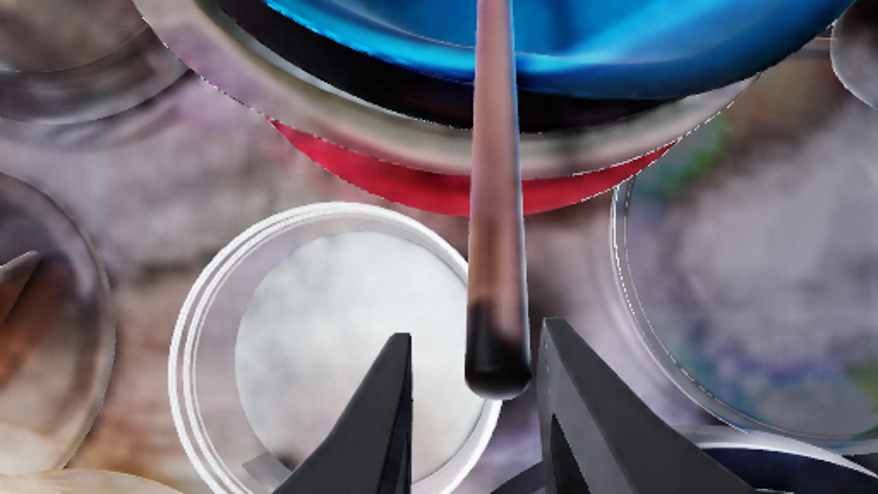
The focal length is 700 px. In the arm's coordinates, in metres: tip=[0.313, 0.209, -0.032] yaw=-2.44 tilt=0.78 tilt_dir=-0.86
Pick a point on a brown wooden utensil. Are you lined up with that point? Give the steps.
Brown wooden utensil: at (503, 261)
Going straight down, the gripper lands at: (473, 354)
Offset right in the image ≈ 0.006 m
Offset up in the image ≈ 0.016 m
Image right, in the arm's axes = (cos(yaw), sin(yaw)) = (cos(-2.44), sin(-2.44)) = (-0.764, -0.645)
Image up, in the arm's axes = (-sin(yaw), cos(yaw)) = (0.645, -0.764)
Move = offset right · image right + offset up · image up = 0.006 · (-0.764, -0.645) + 0.016 · (0.645, -0.764) = (0.006, -0.016) m
Target = tip + move = (0.313, 0.209) + (0.006, -0.016) = (0.319, 0.193) m
Length of the move = √(0.006² + (-0.016)²) = 0.017 m
Lined up (within 0.02 m)? 0.017 < 0.02, so yes
